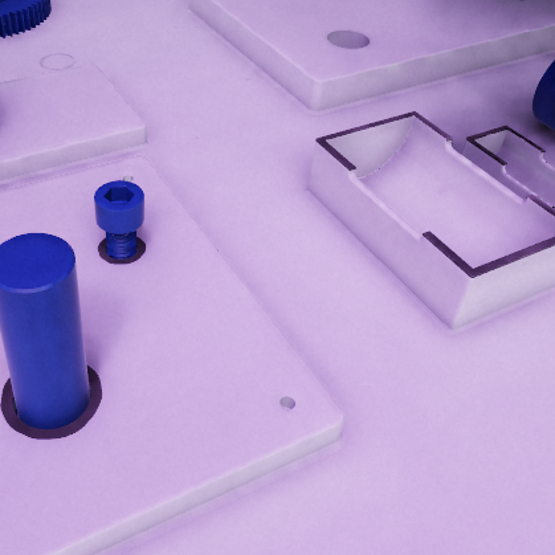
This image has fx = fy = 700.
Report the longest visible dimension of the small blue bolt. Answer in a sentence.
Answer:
I'd say 2.1 centimetres.
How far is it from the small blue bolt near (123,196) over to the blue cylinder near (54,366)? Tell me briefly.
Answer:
Roughly 5.9 centimetres in a straight line.
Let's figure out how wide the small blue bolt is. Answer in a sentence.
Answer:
It's about 1.2 centimetres across.
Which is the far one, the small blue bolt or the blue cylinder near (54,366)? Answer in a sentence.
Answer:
The small blue bolt, it's more distant.
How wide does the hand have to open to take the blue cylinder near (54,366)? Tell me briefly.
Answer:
The blue cylinder near (54,366): about 1.5 centimetres.
